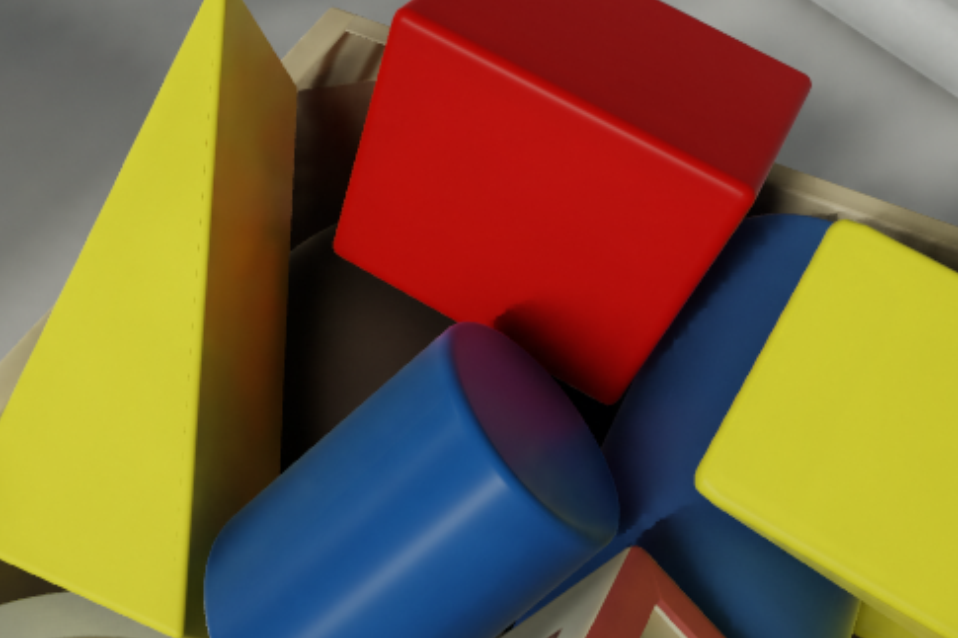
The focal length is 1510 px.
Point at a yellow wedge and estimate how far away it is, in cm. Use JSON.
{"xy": [147, 362], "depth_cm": 13.8}
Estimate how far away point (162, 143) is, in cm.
14.6
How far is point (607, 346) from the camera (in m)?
0.153
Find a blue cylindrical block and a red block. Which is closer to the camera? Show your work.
Blue cylindrical block: at (370, 546), depth ≈ 11.9 cm
Red block: at (563, 135), depth ≈ 14.6 cm
Comparison: 11.9 < 14.6
Closer to the camera: blue cylindrical block
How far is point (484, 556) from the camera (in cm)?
11.7
